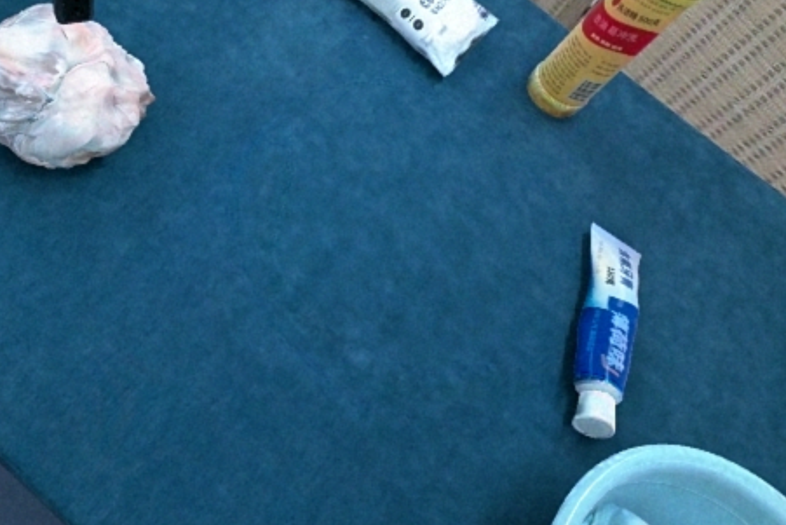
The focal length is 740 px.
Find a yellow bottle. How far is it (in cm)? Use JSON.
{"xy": [555, 84], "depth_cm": 73.4}
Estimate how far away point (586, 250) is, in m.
0.68
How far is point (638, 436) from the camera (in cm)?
59.5
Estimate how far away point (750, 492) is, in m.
0.49
